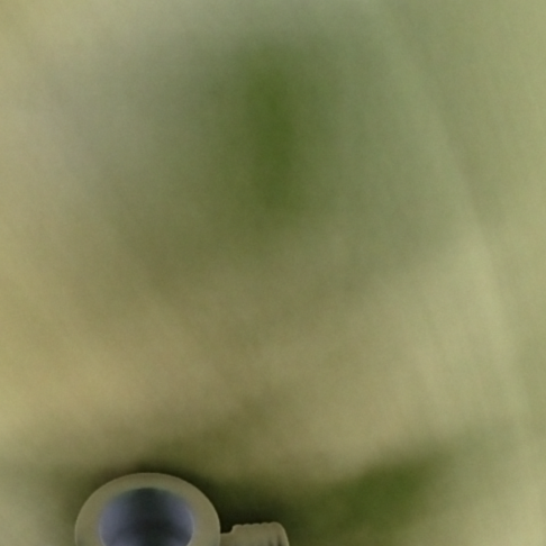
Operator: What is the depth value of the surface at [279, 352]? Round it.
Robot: 3in
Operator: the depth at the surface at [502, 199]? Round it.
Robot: 3in
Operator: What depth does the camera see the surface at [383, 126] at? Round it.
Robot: 3in
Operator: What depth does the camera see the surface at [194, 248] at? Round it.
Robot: 3in
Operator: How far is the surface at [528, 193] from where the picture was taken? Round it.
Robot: 3in
